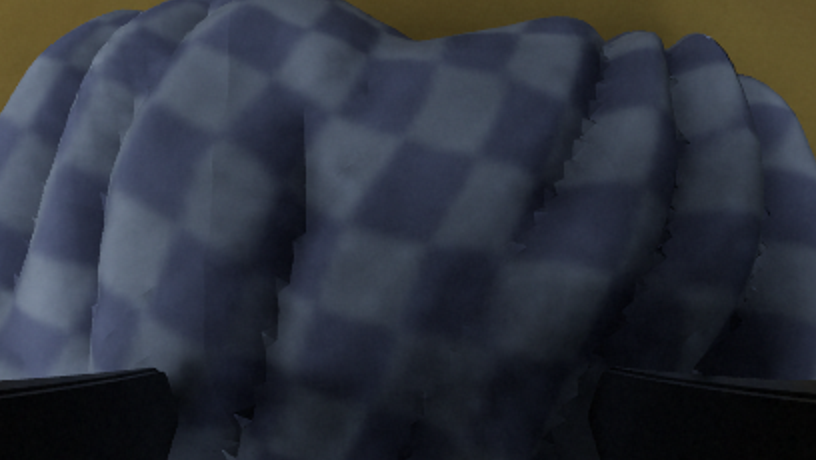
Q1. distance from fingertips to the spot at (543,145)?
A: 31 millimeters
B: 57 millimeters
C: 16 millimeters
A1. B

Q2. How far must the end effector travel sideways and vertically to aim directly at the spot at (221,263)?
A: left by 28 millimeters, then up by 11 millimeters
B: right by 28 millimeters, then up by 11 millimeters
A2. A

Q3. Does the TCP fall short of the spot at (221,263) after 40 millimeters along its heading?
A: Yes
B: No
A3. B

